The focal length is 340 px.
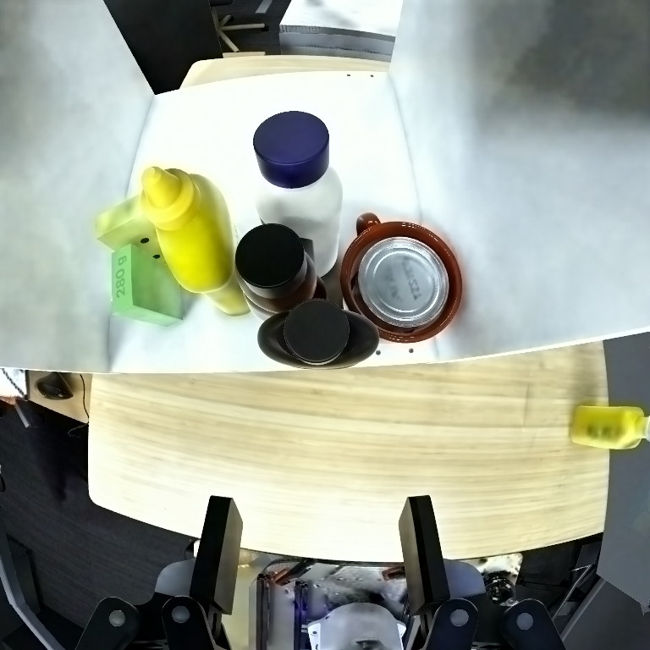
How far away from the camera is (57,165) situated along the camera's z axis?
20.5cm

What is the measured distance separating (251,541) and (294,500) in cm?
7.3

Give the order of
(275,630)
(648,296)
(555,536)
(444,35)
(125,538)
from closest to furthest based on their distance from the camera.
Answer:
(648,296)
(444,35)
(555,536)
(275,630)
(125,538)

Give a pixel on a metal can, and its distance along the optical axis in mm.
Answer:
(402, 300), 237 mm

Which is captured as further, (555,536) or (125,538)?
(125,538)

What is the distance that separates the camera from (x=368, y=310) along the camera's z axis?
0.240 metres

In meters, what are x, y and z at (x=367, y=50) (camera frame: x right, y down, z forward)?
(0.089, -0.569, 0.527)

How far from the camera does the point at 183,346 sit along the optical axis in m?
0.305

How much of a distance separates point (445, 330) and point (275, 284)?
17.5 cm

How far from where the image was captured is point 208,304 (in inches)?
12.29

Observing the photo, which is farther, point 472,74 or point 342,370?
point 342,370

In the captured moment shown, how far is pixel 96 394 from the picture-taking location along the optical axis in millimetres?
334

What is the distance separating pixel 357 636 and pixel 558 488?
390 millimetres

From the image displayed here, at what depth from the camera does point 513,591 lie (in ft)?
1.490

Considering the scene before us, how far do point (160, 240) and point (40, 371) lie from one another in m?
0.799

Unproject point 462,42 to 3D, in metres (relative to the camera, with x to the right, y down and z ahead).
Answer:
(0.097, -0.199, 0.163)

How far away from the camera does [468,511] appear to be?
0.316m

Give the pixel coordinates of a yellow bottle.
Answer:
(587, 430)

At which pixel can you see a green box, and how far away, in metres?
(143, 291), 0.234 metres

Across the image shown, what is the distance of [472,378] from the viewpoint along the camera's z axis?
34.0 centimetres
